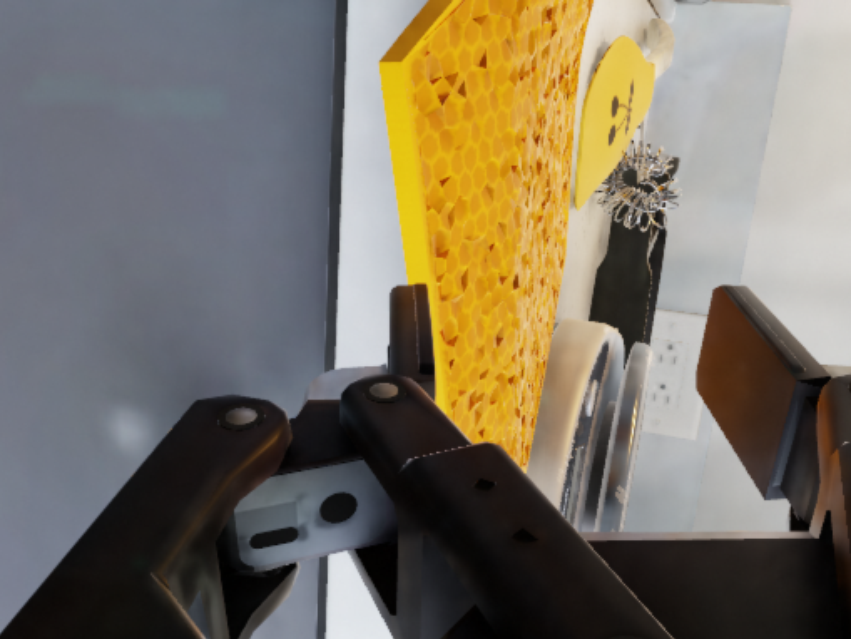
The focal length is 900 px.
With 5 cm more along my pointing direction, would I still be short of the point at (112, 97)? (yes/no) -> yes
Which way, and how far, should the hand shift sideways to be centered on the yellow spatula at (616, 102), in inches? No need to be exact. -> Close to 3 in right.
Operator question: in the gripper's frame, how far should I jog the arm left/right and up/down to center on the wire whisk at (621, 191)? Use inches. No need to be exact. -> It's 3 in right and 2 in down.
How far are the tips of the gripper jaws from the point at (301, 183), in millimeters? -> About 117 mm.
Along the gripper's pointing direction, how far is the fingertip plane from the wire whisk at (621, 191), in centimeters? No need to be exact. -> Roughly 27 cm ahead of the tips.
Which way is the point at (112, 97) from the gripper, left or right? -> Left, I think.
